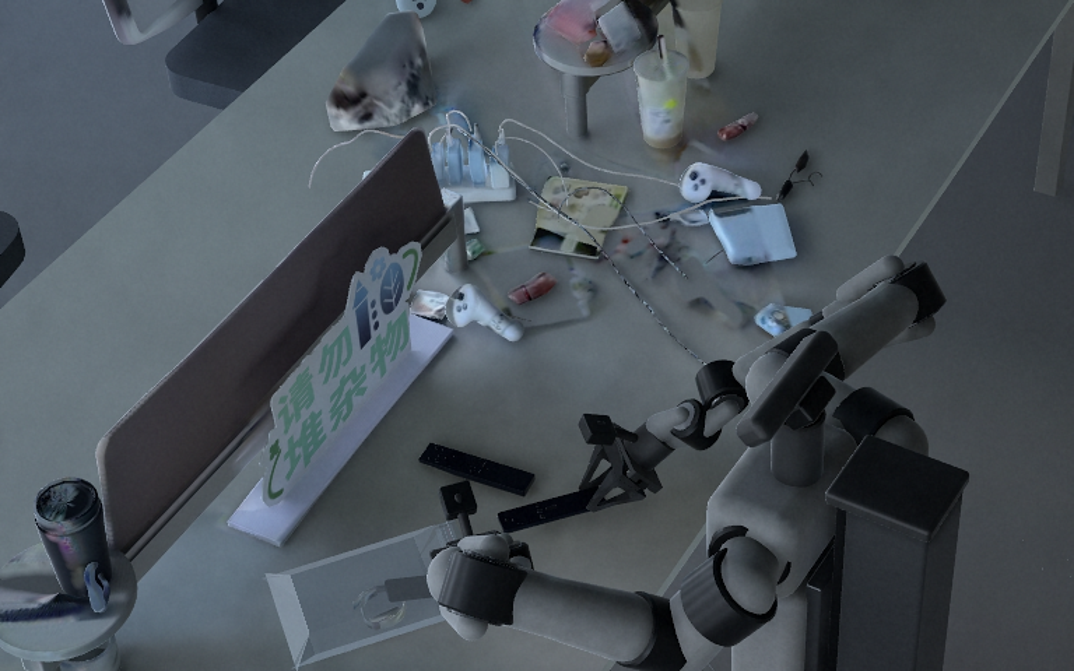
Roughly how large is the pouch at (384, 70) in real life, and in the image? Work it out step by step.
Physical size ≈ 17.5 cm
Edge pixels: (337, 79), (430, 62)
Apparent size = √((430 − 337)² + (79 − 62)²) = 95 px
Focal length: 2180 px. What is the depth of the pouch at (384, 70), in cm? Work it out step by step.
Distance from the camera = focal length × physical size ÷ apparent size = 2180 × 17.5 ÷ 95 = 401.6 cm
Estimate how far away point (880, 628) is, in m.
2.51
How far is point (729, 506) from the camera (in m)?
2.47
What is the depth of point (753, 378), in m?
2.68
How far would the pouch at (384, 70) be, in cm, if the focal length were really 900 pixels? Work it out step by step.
Distance from the camera = focal length × physical size ÷ apparent size = 900 × 17.5 ÷ 95 = 165.8 cm
